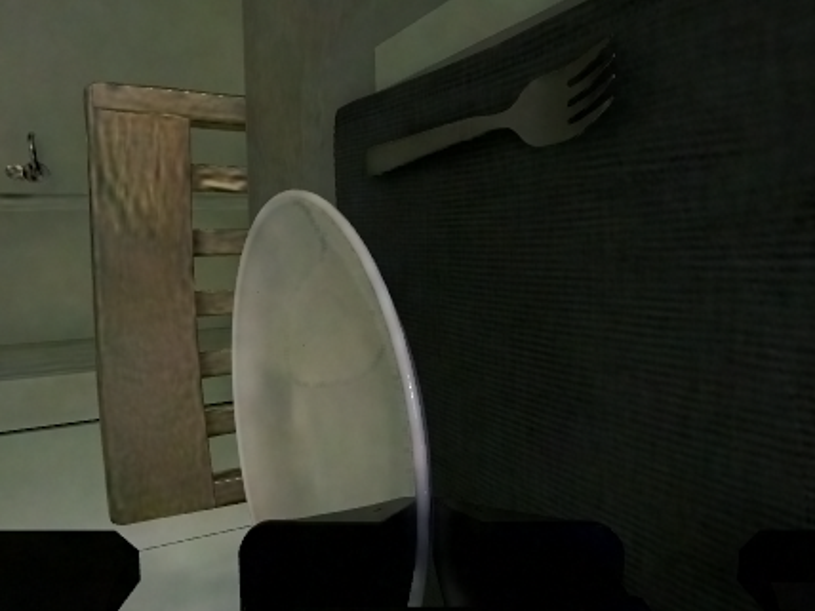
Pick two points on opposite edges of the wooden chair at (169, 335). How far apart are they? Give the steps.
Actual size ≈ 41.6 cm
Endpoints: (163, 87), (175, 515)
Size in the image = √((175 - 163)² + (515 - 87)²) = 428 px
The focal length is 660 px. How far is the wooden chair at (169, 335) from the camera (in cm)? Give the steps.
Depth = focal length × actual size / size in the image = 660 × 41.6 / 428 = 64.1 cm
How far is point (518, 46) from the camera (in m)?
0.247
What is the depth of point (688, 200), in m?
0.187
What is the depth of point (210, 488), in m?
0.655
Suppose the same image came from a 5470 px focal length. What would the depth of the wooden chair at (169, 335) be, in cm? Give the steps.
Depth = focal length × actual size / size in the image = 5470 × 41.6 / 428 = 531.7 cm
